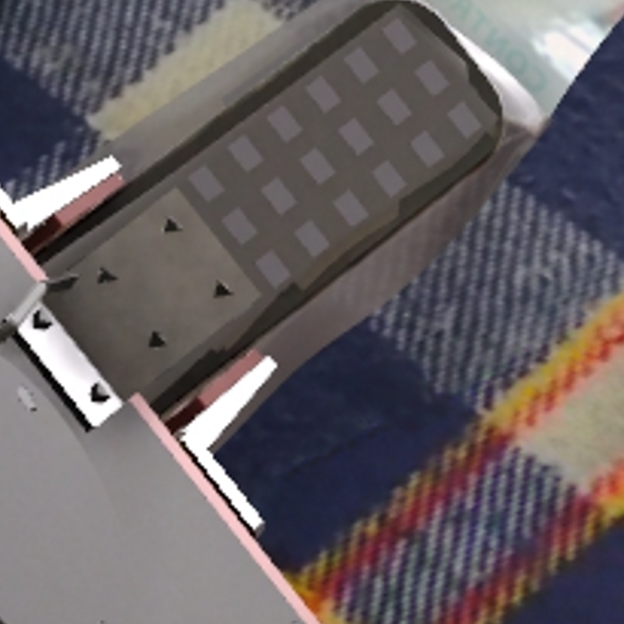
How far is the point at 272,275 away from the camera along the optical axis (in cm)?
99.6

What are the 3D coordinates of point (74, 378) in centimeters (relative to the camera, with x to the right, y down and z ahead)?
(-4.6, 1.3, 88.8)

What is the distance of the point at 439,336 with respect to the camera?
1074mm

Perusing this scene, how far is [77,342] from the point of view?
35.34 inches

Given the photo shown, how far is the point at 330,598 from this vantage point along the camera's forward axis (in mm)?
1029

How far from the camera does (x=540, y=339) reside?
1.07 meters

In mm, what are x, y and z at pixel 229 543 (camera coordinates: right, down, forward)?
(-16, 45, 903)

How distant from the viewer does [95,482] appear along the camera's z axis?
27.97 inches

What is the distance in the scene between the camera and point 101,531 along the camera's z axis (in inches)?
27.74

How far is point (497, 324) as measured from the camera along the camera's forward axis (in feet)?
3.52

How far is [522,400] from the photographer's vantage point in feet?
3.47
